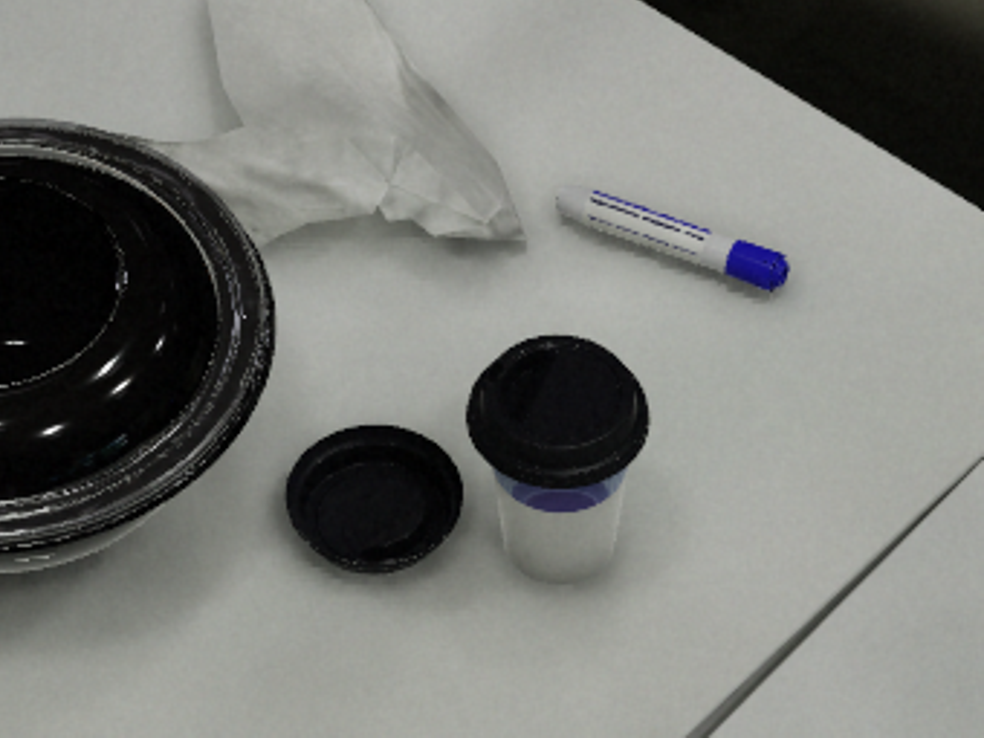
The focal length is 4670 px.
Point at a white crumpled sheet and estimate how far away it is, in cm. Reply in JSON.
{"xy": [334, 79], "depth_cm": 232.3}
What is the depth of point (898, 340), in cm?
224.0
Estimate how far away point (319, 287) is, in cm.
227.8
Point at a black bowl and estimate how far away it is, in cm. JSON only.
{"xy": [15, 560], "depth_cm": 208.6}
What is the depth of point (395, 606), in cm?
214.6
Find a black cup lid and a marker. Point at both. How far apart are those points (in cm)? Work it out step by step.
Black cup lid: pixel (348, 516), depth ≈ 218.0 cm
Marker: pixel (606, 212), depth ≈ 228.1 cm
Gap across the image ≈ 19.1 cm
Depth gap = 228.1 − 218.0 = 10.1 cm
Distance = √(gap across the image² + depth gap²) = √(19.1² + 10.1²) = 21.6 cm
